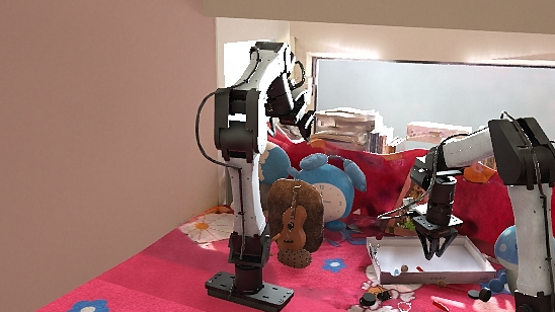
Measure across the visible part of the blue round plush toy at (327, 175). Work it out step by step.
Actual size ≈ 20.1 cm
Opposite edges: (313, 154), (350, 210)
Apparent size = √((350 - 313)² + (210 - 154)²) = 67 px
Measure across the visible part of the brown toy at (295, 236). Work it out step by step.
Actual size ≈ 22.3 cm
Opposite edges: (295, 180), (295, 268)
Apparent size = 268 - 180 = 88 px
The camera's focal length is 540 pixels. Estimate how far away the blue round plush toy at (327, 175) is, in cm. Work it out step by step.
Distance from the camera = focal length · actual size / apparent size = 540 · 20.1 / 67 = 162.0 cm
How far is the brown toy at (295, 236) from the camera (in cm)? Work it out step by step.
Distance from the camera = focal length · actual size / apparent size = 540 · 22.3 / 88 = 136.8 cm
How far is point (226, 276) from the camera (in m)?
1.257
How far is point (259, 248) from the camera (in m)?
1.168
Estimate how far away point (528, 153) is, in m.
0.945
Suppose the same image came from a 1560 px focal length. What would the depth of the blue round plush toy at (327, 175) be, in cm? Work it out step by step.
Distance from the camera = focal length · actual size / apparent size = 1560 · 20.1 / 67 = 468.0 cm
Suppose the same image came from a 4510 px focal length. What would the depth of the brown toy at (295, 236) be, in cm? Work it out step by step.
Distance from the camera = focal length · actual size / apparent size = 4510 · 22.3 / 88 = 1142.9 cm
